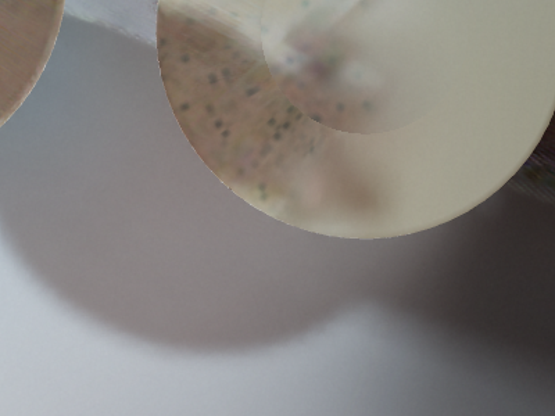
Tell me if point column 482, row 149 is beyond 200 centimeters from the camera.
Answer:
no
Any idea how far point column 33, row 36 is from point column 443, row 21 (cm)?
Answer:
11.9
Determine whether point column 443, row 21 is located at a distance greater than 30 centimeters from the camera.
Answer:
yes
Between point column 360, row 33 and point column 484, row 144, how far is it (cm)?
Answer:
4.9
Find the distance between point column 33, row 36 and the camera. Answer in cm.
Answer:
67.6
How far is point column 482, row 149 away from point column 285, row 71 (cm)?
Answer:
6.2
